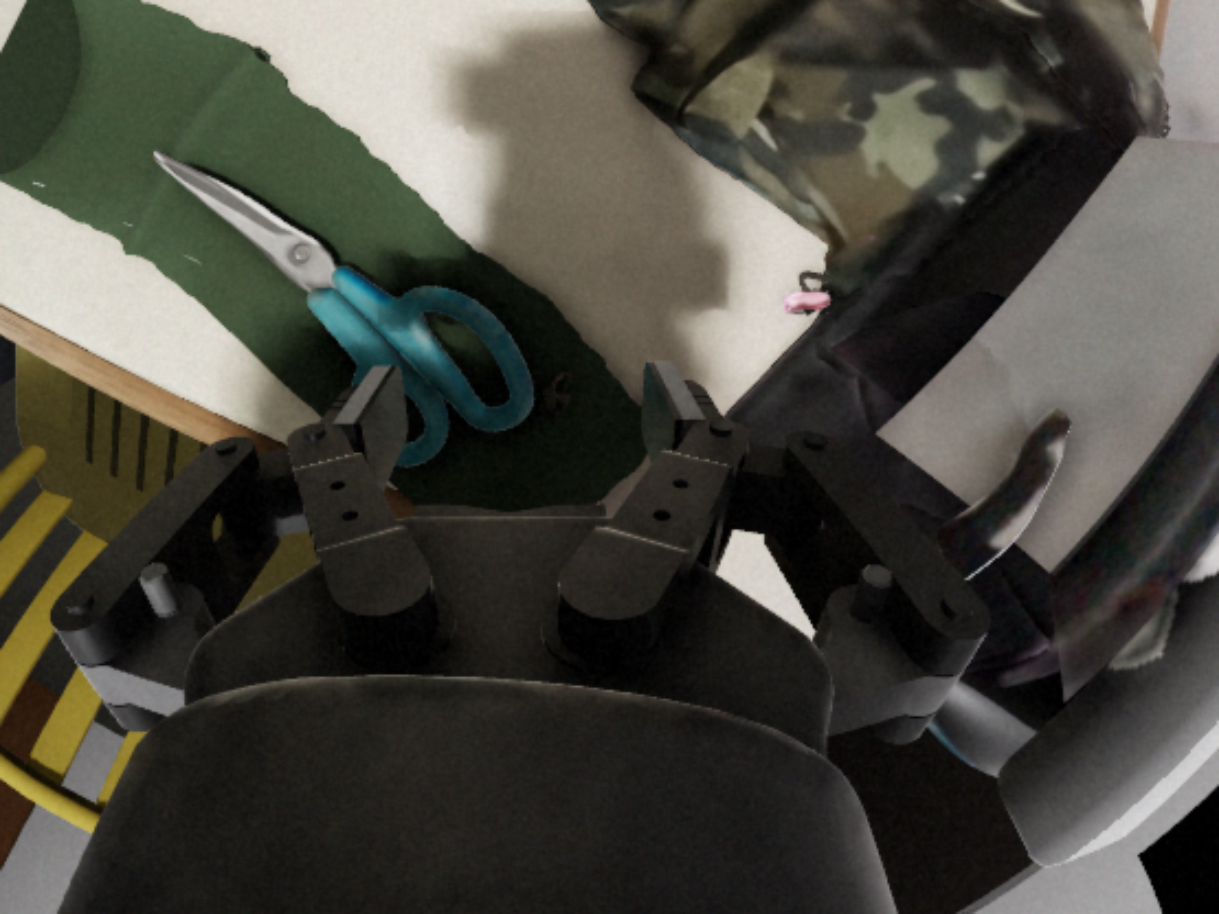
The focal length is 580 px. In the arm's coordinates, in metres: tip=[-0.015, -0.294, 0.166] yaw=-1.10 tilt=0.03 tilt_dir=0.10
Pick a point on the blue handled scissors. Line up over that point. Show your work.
Blue handled scissors: pixel (363, 330)
Going straight down, the gripper lands at: (526, 311)
Offset right in the image ≈ -0.069 m
Offset up in the image ≈ -0.003 m
Image right, in the arm's axes = (cos(yaw), sin(yaw)) = (cos(-1.10), sin(-1.10)) = (0.454, -0.891)
Image up, in the arm's axes = (-sin(yaw), cos(yaw)) = (0.891, 0.454)
Move = offset right · image right + offset up · image up = -0.069 · (0.454, -0.891) + (-0.003) · (0.891, 0.454) = (-0.034, 0.060) m
Goal = tip + move = (-0.015, -0.294) + (-0.034, 0.060) = (-0.049, -0.234) m
Length of the move = √((-0.034)² + 0.060²) = 0.069 m
Already lined up (within 0.02 m)? 0.069 ≥ 0.02, so no
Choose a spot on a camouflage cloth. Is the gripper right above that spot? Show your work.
Camouflage cloth: pixel (870, 62)
Going straight down, the gripper lands at: (526, 311)
Offset right in the image ≈ 0.137 m
Offset up in the image ≈ 0.112 m
Image right, in the arm's axes = (cos(yaw), sin(yaw)) = (cos(-1.10), sin(-1.10)) = (0.454, -0.891)
Image up, in the arm's axes = (-sin(yaw), cos(yaw)) = (0.891, 0.454)
Move = offset right · image right + offset up · image up = 0.137 · (0.454, -0.891) + 0.112 · (0.891, 0.454) = (0.162, -0.071) m
Goal = tip + move = (-0.015, -0.294) + (0.162, -0.071) = (0.147, -0.365) m
Length of the move = √(0.162² + (-0.071)²) = 0.177 m
Lined up (within 0.02 m)? 0.177 ≥ 0.02, so no
